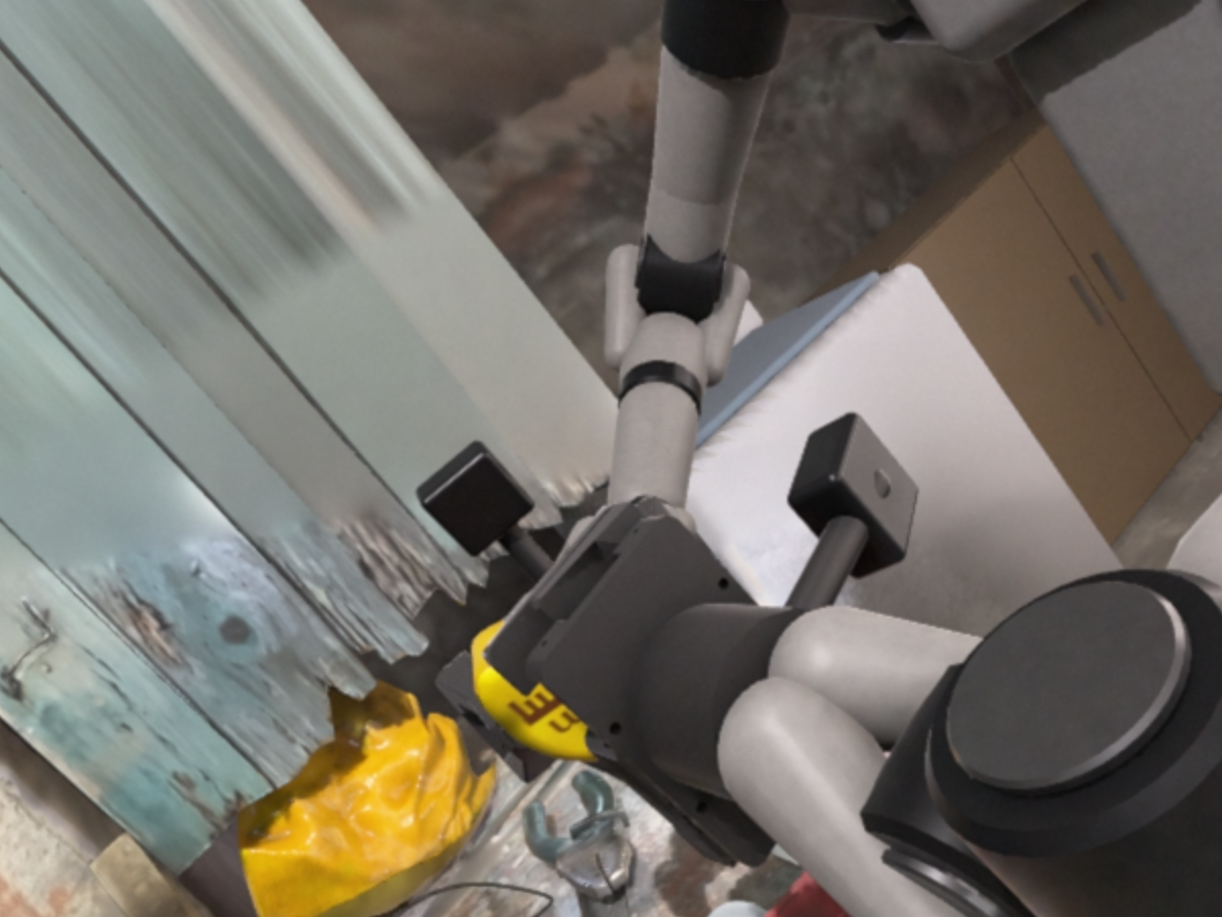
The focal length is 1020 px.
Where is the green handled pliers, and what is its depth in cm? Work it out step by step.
Pixel: (586, 838)
Opposite edges: (547, 862), (626, 813)
Apparent span = √((626 − 547)² + (862 − 813)²) = 93 px
Physical span ≈ 6.6 cm
Depth = focal length × physical span ÷ apparent span = 1020 × 6.6 ÷ 93 = 72.4 cm
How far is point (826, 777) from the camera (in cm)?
24.4
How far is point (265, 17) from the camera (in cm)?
97.6
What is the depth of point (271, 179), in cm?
94.1
